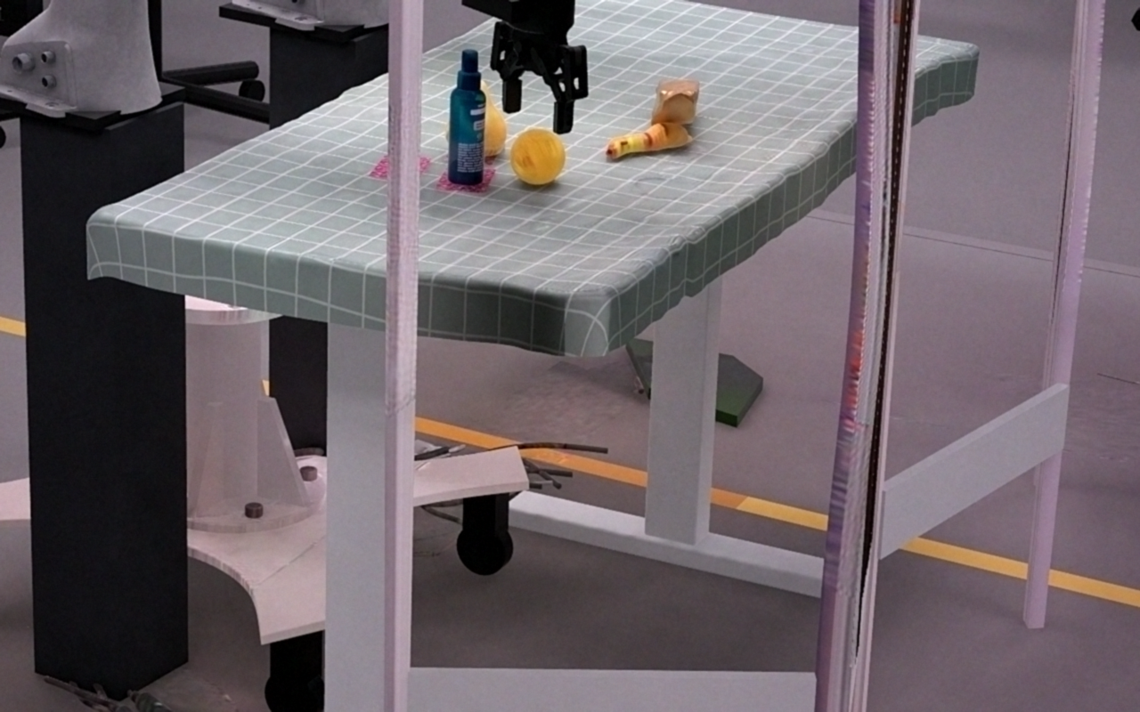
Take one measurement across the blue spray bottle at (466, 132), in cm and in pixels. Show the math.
Physical size ≈ 12.8 cm
Endpoints: (465, 185), (468, 73)
Size in pixels = sqrt((468 - 465)^2 + (185 - 73)^2) = 112 px
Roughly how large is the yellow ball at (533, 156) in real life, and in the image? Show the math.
Physical size ≈ 6.3 cm
Endpoints: (509, 156), (565, 156)
Size in pixels = 565 - 509 = 56 px
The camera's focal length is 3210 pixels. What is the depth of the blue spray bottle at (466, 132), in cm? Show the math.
Depth = focal length * physical size / size in pixels = 3210 * 12.8 / 112 = 366.9 cm
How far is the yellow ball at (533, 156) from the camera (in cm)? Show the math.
Depth = focal length * physical size / size in pixels = 3210 * 6.3 / 56 = 361.1 cm
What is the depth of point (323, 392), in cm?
439.9
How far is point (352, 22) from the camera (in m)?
4.217
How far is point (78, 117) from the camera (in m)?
3.796
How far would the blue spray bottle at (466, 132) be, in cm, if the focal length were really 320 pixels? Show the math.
Depth = focal length * physical size / size in pixels = 320 * 12.8 / 112 = 36.6 cm
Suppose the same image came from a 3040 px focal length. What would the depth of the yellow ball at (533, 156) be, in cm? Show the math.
Depth = focal length * physical size / size in pixels = 3040 * 6.3 / 56 = 342.0 cm
